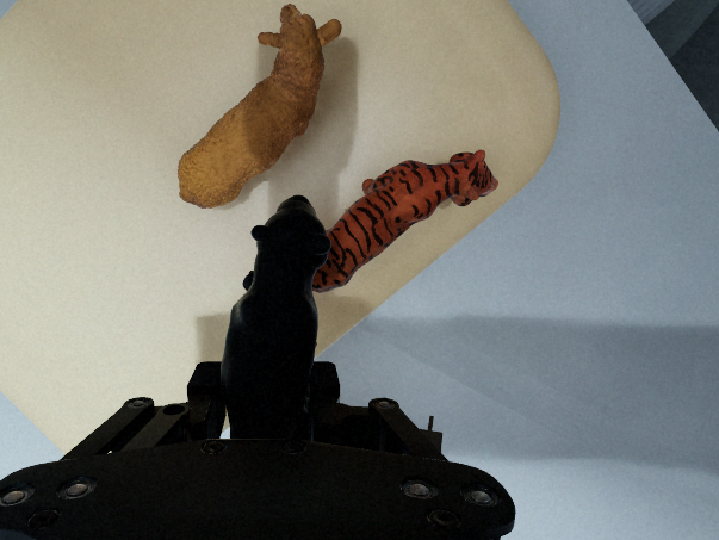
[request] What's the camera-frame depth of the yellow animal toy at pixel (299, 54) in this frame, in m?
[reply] Approximately 0.185 m
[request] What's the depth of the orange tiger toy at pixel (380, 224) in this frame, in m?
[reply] Approximately 0.209 m
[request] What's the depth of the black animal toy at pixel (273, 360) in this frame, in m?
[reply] Approximately 0.132 m
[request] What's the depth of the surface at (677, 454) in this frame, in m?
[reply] Approximately 0.384 m
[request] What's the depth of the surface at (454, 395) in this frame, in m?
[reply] Approximately 0.363 m
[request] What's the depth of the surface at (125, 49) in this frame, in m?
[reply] Approximately 0.234 m
